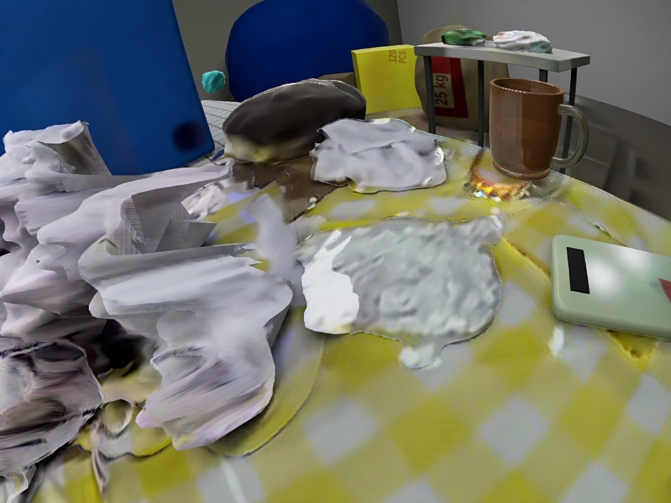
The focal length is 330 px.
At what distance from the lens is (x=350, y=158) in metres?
0.355

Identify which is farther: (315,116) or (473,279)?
(315,116)

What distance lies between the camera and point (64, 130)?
0.201 m

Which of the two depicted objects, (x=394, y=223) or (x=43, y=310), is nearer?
(x=43, y=310)

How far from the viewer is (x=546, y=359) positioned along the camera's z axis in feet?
0.491

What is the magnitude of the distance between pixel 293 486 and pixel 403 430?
0.193 ft

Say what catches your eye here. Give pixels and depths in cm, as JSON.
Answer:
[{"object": "white crumpled cloth", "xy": [520, 41], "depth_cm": 102.7}, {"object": "brown mug", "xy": [533, 153], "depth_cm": 26.7}]

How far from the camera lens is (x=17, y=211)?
136 millimetres

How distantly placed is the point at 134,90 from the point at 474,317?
1.675ft

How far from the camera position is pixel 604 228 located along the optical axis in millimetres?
218

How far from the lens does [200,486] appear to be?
4.97 inches

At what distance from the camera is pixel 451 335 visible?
0.570ft

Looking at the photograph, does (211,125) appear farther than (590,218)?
Yes

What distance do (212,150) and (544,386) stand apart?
0.546 m

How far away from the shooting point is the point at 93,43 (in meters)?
0.309

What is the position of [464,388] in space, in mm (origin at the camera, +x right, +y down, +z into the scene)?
(66, 70, 150)

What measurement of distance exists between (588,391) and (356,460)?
127mm

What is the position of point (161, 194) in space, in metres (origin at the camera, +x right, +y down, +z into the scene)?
(-0.123, -0.040, 0.209)
